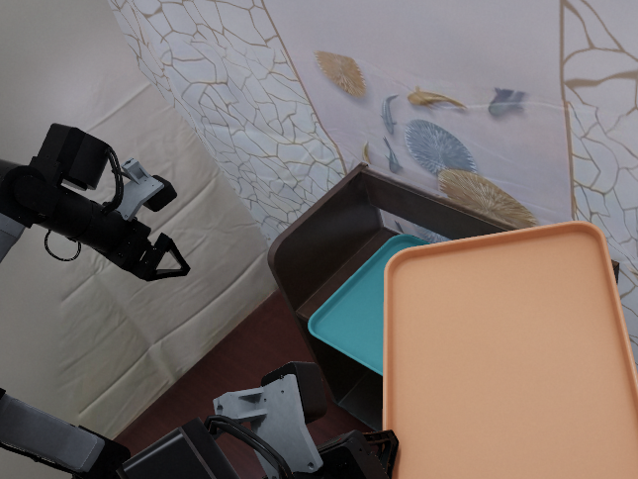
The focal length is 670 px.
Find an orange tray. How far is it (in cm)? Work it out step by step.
Location: (528, 410)
Edge pixels: (382, 392), (636, 371)
Apparent size = √((636 - 382)² + (392 - 371)²) = 255 px
Real size ≈ 21.6 cm
Depth = focal length × real size / apparent size = 670 × 21.6 / 255 = 56.8 cm
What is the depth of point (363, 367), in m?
1.151
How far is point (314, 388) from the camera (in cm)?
48.2
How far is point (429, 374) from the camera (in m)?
0.602
